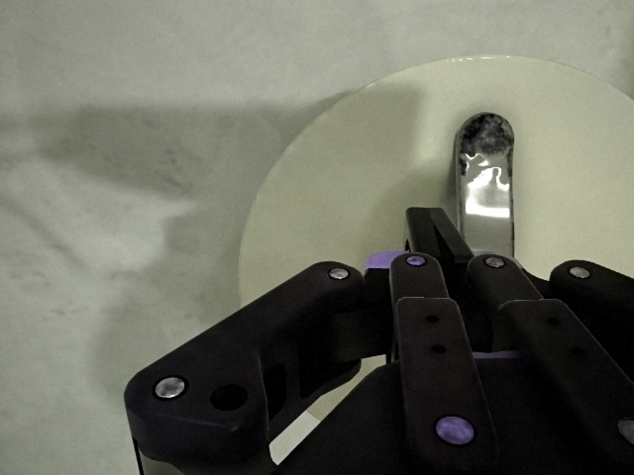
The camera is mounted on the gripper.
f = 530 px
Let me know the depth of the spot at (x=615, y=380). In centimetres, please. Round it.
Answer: About 8 centimetres from the camera.
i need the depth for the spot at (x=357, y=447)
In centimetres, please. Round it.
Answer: It's about 8 centimetres away.
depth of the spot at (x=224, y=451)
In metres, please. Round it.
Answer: Estimated at 0.08 metres.
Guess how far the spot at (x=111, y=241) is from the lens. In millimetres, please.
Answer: 362 millimetres or so.
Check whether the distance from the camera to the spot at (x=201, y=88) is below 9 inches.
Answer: no
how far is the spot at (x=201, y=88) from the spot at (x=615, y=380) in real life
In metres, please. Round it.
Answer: 0.29 metres
